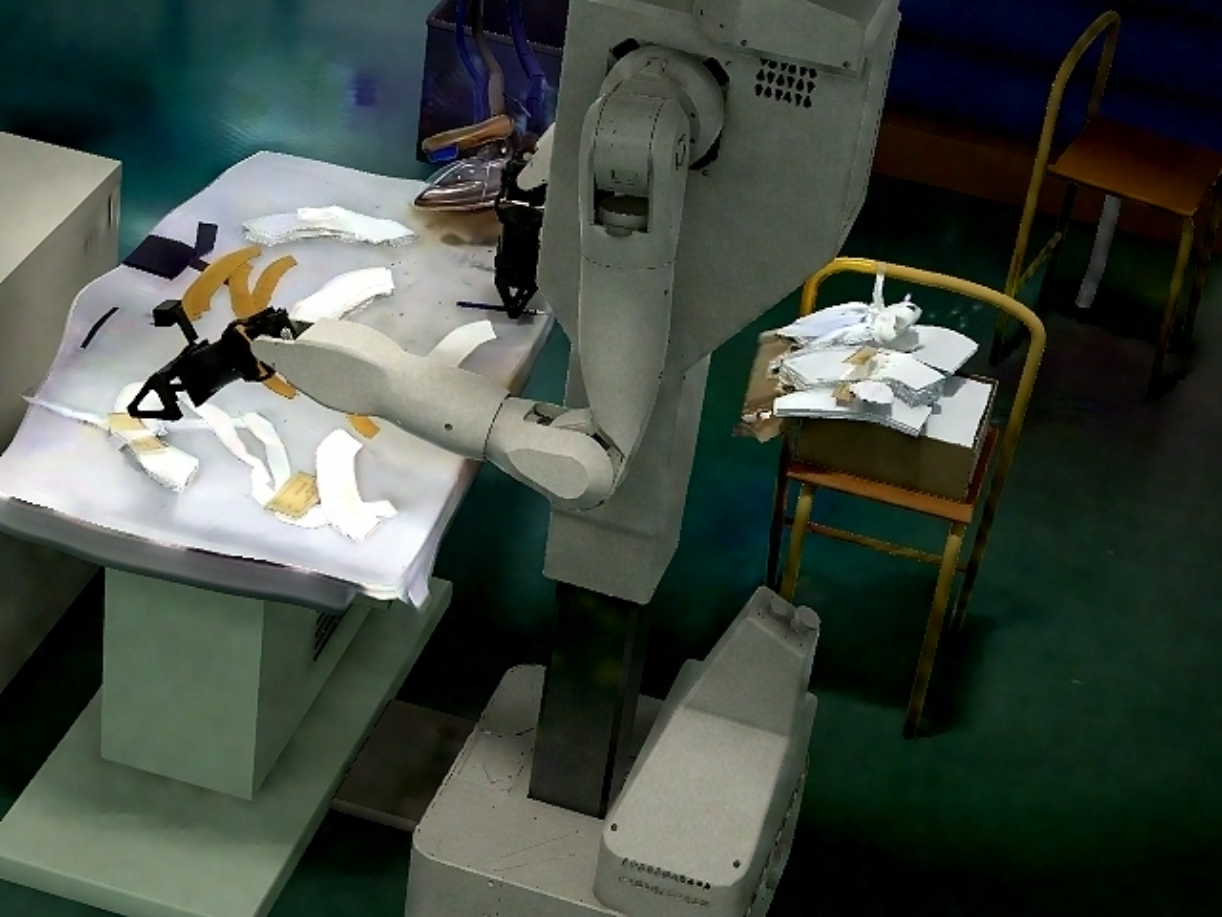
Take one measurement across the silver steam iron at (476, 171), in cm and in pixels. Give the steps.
Physical size ≈ 13.4 cm
Edge pixels: (462, 128), (487, 205)
Size in the image = √((487 − 462)² + (205 − 128)²) = 81 px
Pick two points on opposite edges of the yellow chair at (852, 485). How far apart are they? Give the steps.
Physical size ≈ 39.2 cm
Edge pixels: (777, 464), (990, 525)
Size in the image = √((990 − 777)² + (525 − 464)²) = 222 px
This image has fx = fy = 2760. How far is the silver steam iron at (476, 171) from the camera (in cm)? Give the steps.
Depth = focal length × physical size / size in the image = 2760 × 13.4 / 81 = 456.6 cm
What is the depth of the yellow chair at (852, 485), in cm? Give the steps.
Depth = focal length × physical size / size in the image = 2760 × 39.2 / 222 = 487.4 cm
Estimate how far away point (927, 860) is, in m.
4.479
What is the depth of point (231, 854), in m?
4.220
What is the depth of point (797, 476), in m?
4.560
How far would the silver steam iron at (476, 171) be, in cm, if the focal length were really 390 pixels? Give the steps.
Depth = focal length × physical size / size in the image = 390 × 13.4 / 81 = 64.5 cm
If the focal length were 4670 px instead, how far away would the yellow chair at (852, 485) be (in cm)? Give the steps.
Depth = focal length × physical size / size in the image = 4670 × 39.2 / 222 = 824.6 cm
